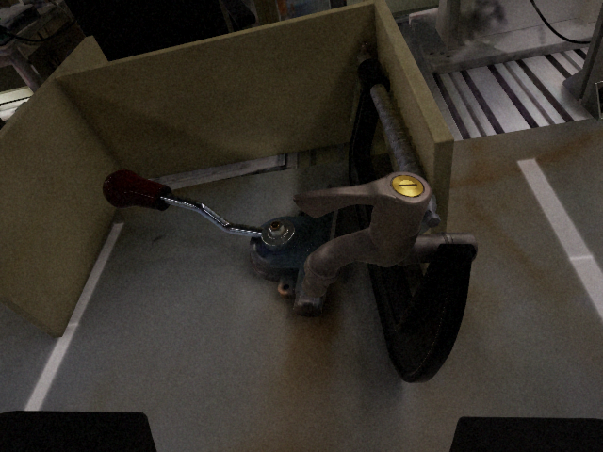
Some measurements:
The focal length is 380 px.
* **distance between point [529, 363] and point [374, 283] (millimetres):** 134
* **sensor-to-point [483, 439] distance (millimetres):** 43
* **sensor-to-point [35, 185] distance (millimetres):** 401
